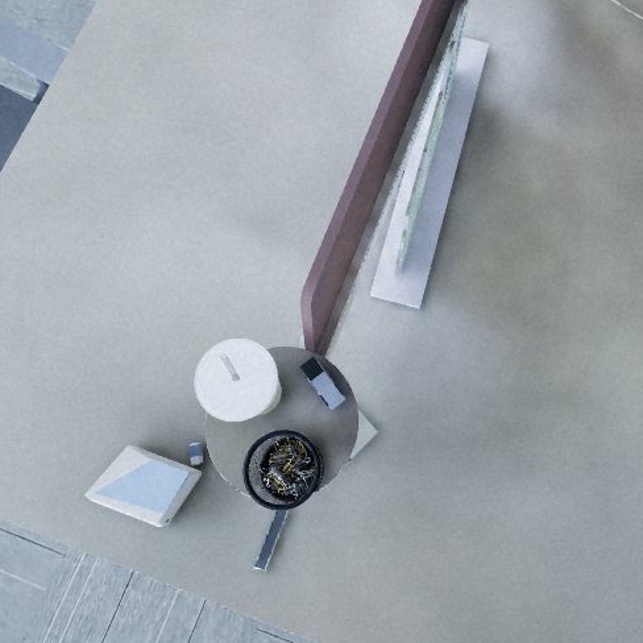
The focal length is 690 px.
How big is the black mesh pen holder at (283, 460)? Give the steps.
Real size ≈ 8.7 cm
Edges: (253, 499), (310, 441)
Size in pixels = sqrt((310 - 253)^2 + (499 - 441)^2) = 81 px
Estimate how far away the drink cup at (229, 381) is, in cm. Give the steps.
Real size ≈ 8.9 cm
Edges: (196, 393), (276, 366)
Size in pixels = sqrt((276 - 196)^2 + (393 - 366)^2) = 84 px
Distance = focal length * real size / size in pixels = 690 * 8.9 / 84 = 73.1 cm
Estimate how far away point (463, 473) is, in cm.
101.5
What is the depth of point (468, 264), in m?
1.102
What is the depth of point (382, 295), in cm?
107.0
